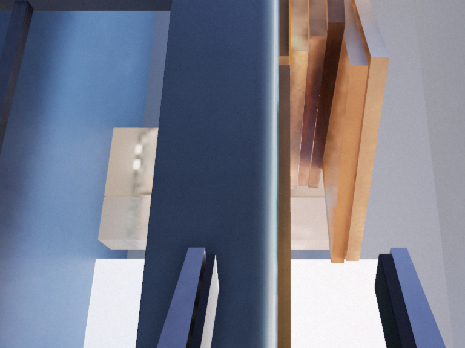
<question>Is the gripper going to be short of the point at column 226, row 218 even after moving 5 cm in the direction it points?
[a] Yes [b] No</question>
<answer>[b]</answer>
<question>how far left-right is the point at column 202, row 141 relative to the hand
[a] 3.1 cm to the right [b] 3.1 cm to the left</question>
<answer>[b]</answer>
<question>Tell me the sideways distance I'd have to cover to line up with the point at column 226, row 218.
[a] 2.2 cm to the left [b] 2.2 cm to the right</question>
<answer>[a]</answer>
<question>Relative to my fingertips, how far to the side is the point at column 241, row 150?</question>
<answer>1.8 cm to the left.</answer>
<question>How far past the fingertips, in the pointing direction, is the point at column 241, row 150?
[a] 5.4 cm [b] 10.6 cm [c] 20.8 cm [d] 41.0 cm</question>
<answer>[a]</answer>
